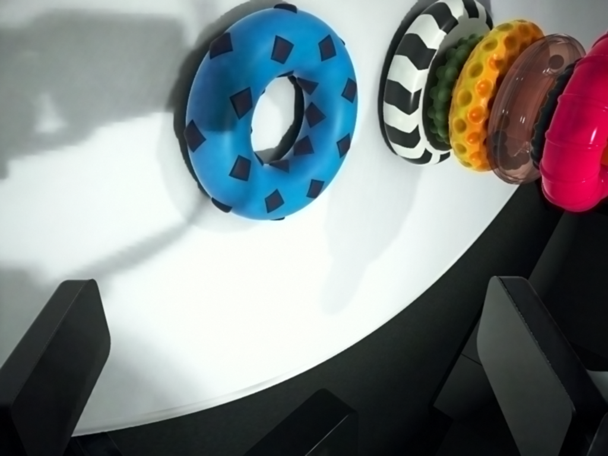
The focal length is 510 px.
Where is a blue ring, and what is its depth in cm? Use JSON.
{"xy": [257, 46], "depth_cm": 20.0}
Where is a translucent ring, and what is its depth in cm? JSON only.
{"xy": [511, 125], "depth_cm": 26.3}
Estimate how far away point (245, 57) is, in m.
0.198
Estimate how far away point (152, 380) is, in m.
0.257
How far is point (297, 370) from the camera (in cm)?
35.1
